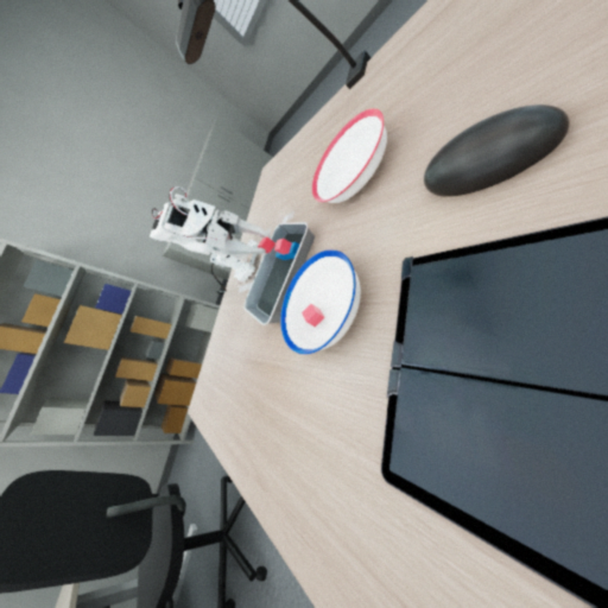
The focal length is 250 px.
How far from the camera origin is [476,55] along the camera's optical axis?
282 millimetres

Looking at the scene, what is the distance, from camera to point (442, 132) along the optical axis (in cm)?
28.7

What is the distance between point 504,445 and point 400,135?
0.371 m

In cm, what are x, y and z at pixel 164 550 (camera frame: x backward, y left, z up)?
(-114.3, 64.5, -113.9)

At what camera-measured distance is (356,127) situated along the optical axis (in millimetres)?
389

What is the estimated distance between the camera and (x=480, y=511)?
0.161 metres

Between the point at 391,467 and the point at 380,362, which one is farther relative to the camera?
the point at 380,362

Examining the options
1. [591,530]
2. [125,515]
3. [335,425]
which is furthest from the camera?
[125,515]

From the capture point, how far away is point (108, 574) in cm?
91.4

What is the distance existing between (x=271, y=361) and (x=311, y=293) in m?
0.142

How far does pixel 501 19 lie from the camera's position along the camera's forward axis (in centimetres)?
27.0

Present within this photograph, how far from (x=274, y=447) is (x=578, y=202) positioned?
400 millimetres

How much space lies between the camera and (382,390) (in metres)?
0.246

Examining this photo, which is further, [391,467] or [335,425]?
[335,425]

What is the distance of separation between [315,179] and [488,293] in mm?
338

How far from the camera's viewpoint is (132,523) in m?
1.100

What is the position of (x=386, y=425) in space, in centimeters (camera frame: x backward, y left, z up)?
(-23.0, -7.7, -11.3)

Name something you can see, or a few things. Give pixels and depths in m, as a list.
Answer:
- mouse (457,170): 0.225 m
- red rimmed white dish (335,184): 0.423 m
- blue rimmed white dish (316,278): 0.371 m
